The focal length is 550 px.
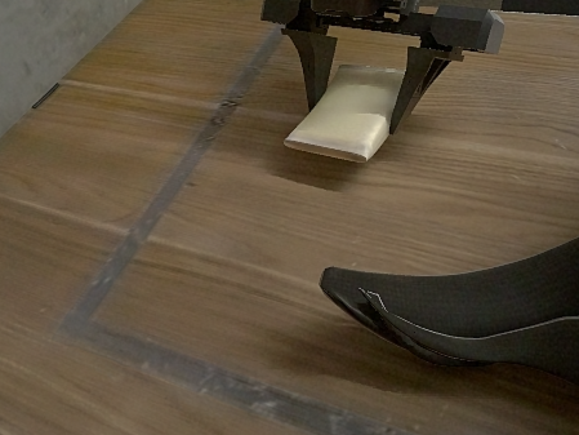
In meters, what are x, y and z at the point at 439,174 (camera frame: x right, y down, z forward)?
(0.120, -0.035, 0.465)

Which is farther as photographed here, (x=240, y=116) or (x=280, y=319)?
(x=240, y=116)

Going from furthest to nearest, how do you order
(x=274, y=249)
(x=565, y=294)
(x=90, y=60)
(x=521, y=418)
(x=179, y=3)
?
(x=179, y=3) → (x=90, y=60) → (x=274, y=249) → (x=565, y=294) → (x=521, y=418)

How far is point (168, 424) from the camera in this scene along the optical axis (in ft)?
1.137

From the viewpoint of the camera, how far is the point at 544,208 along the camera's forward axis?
1.415 ft

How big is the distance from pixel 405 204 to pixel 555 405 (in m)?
0.174

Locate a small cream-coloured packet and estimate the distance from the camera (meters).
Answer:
(352,124), 0.454 meters

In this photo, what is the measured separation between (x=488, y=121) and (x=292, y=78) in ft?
0.644

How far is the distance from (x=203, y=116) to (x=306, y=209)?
0.170 metres

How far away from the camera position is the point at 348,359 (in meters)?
0.365

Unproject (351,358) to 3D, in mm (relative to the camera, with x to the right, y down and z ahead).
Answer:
(39, 91, 366)

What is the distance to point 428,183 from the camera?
460 mm

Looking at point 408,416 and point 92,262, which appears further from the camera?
point 92,262

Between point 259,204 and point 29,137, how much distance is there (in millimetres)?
281

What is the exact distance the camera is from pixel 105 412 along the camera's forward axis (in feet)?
1.165

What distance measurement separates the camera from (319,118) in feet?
1.528

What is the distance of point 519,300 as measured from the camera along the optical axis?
358 mm

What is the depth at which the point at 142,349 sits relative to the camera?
0.383 m
